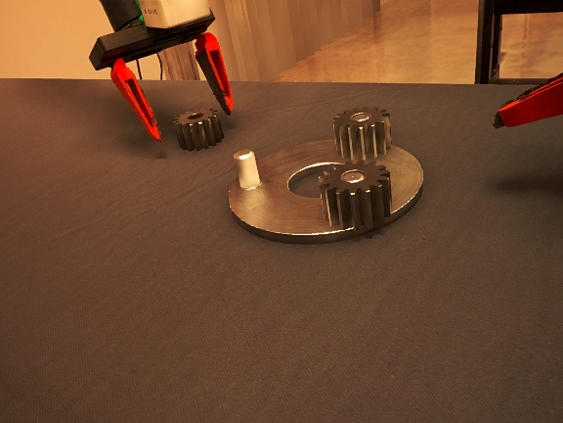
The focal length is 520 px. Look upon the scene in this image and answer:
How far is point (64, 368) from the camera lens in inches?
10.14

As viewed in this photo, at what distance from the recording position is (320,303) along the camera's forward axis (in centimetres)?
26.7

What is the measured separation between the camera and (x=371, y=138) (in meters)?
0.37

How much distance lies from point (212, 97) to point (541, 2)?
0.46 m

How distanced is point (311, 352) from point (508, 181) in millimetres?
186

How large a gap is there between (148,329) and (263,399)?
83mm

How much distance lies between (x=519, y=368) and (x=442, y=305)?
4.8 centimetres

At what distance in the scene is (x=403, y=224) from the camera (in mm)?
315

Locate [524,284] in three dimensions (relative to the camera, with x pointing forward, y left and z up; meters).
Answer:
(0.253, -0.120, -0.036)

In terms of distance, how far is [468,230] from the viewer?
29.8 centimetres

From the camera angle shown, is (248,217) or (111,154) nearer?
(248,217)

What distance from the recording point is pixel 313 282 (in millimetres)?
282

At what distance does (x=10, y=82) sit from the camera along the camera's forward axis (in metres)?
0.86

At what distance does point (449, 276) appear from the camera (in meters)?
0.27

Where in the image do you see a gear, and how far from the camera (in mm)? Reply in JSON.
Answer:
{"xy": [187, 129], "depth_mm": 464}

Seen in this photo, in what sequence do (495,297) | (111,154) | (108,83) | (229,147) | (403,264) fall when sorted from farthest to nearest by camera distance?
(108,83)
(111,154)
(229,147)
(403,264)
(495,297)

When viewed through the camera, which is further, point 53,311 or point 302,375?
point 53,311

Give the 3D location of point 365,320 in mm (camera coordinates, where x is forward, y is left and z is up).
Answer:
(250, -41, -53)
